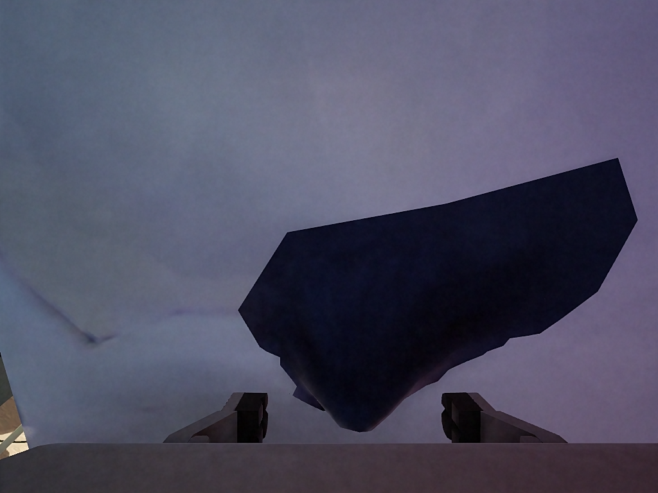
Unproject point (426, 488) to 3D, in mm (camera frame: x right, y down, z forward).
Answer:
(22, 54, 67)

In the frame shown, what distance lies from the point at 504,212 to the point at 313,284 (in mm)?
104

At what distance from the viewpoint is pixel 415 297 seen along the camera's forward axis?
0.505 feet

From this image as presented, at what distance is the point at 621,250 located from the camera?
0.514 feet

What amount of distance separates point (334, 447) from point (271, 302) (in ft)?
0.317

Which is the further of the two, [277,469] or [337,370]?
[337,370]

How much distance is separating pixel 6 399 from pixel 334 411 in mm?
620

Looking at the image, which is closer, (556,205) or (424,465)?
(424,465)

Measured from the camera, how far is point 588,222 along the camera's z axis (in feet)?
0.497

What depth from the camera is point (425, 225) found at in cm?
15.2

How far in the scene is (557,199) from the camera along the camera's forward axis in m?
0.147

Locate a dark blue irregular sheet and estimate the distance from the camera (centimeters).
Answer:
[380,311], 15.2 centimeters

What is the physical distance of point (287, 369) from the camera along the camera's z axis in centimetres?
18.4

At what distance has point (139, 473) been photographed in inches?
2.80

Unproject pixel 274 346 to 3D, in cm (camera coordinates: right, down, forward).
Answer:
(-3.3, 6.0, 18.0)

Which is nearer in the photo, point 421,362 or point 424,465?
point 424,465

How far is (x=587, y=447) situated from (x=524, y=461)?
0.022 m

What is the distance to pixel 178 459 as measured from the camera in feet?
0.248
